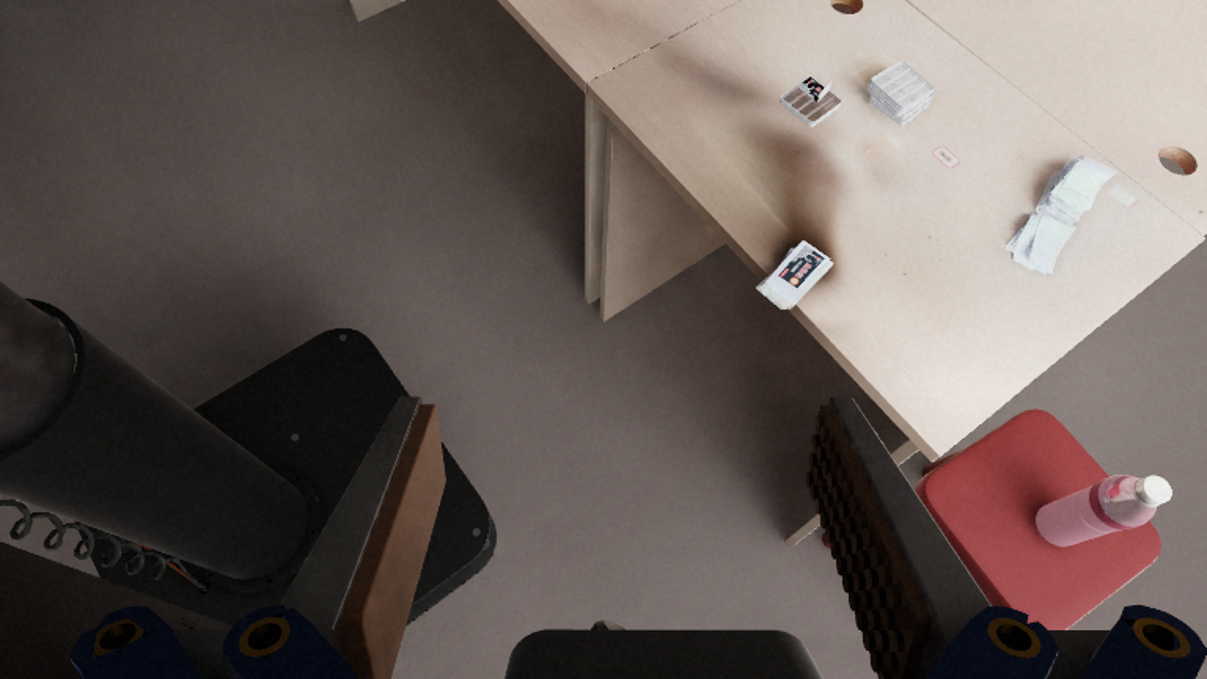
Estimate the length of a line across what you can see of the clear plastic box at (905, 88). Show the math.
Physical size ≈ 6.8 cm
Edge pixels: (884, 70), (919, 101)
Size in the image = √((919 − 884)² + (101 − 70)²) = 47 px
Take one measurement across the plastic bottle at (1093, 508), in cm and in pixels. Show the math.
Physical size ≈ 7.0 cm
Edge pixels: (1087, 489), (1102, 535)
Size in the image = √((1102 − 1087)² + (535 − 489)²) = 48 px
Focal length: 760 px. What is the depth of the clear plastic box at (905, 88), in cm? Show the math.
Distance from the camera = focal length × physical size / size in the image = 760 × 6.8 / 47 = 110.0 cm
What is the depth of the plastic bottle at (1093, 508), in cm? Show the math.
Distance from the camera = focal length × physical size / size in the image = 760 × 7.0 / 48 = 110.8 cm
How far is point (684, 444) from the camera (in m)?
1.66
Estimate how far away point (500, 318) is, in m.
1.78
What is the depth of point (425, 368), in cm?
171.9
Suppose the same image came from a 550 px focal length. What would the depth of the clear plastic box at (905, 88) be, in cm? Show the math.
Distance from the camera = focal length × physical size / size in the image = 550 × 6.8 / 47 = 79.6 cm
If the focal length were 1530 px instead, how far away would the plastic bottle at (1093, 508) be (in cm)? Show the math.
Distance from the camera = focal length × physical size / size in the image = 1530 × 7.0 / 48 = 223.1 cm
